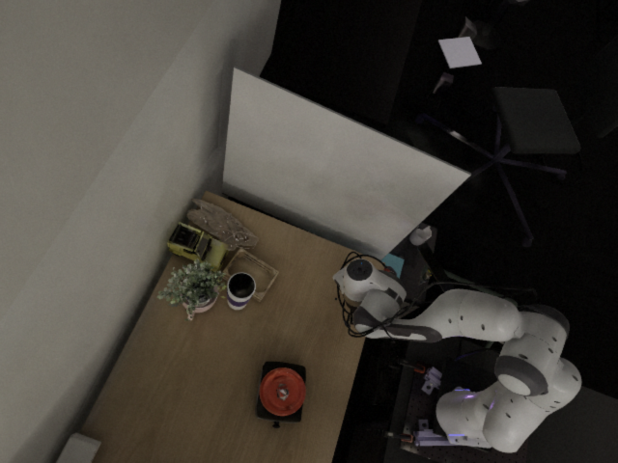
Calculate the distance from the green potted plant @ (204, 285) to the black box @ (268, 366). Answer in feet. Answer: 1.1
the green potted plant @ (204, 285) or point (62, 235) nearer to camera Answer: point (62, 235)
Quick one: depth of the black box @ (268, 366) (feet)? Answer: 4.8
From the camera's point of view, is the red plate @ (284, 409) more than 2 ft away? Answer: Yes.
Do you think point (267, 35) or point (159, 222) is closer to the camera? Answer: point (159, 222)
Taking depth into account, what's the distance between point (206, 52) and the red plate @ (284, 409) (feet)? Answer: 3.4
In this image, is point (357, 419) over 3 ft away from the camera? Answer: Yes.
Tell me the distance from the camera to point (248, 257). Answer in feet. Answer: 5.4
